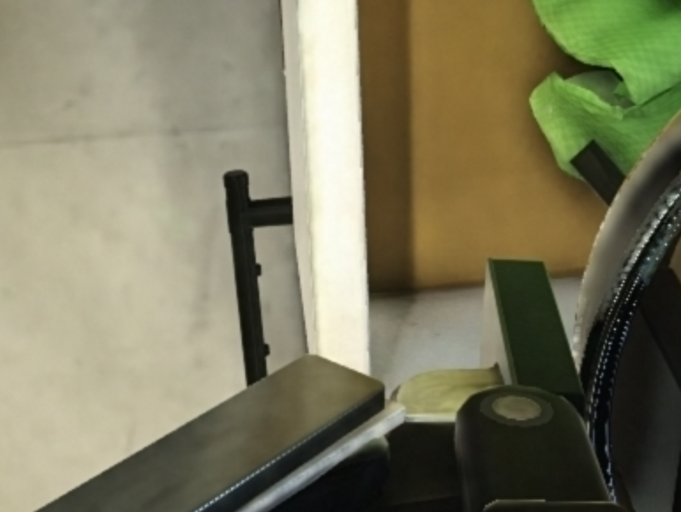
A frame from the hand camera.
1. Camera distance of pixel (359, 233)? [cm]
30.1 cm
2. Camera distance of the black bar handle at pixel (263, 214)? [cm]
71.2 cm
3. Camera distance of pixel (607, 309)? [cm]
14.6 cm
4. Camera distance of pixel (447, 163)? [cm]
36.8 cm
5. Camera distance of pixel (567, 67)? [cm]
36.5 cm
